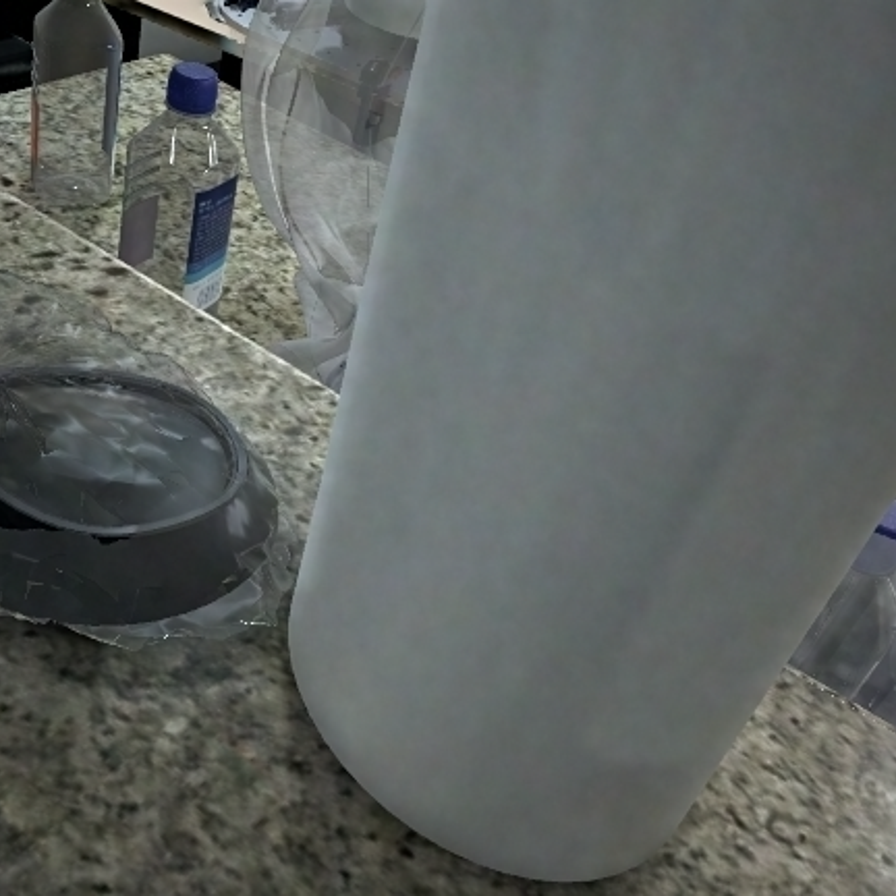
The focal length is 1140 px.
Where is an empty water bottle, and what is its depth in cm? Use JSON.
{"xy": [69, 63], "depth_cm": 81.8}
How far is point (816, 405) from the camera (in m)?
0.253
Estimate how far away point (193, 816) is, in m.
0.376
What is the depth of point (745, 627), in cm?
30.2
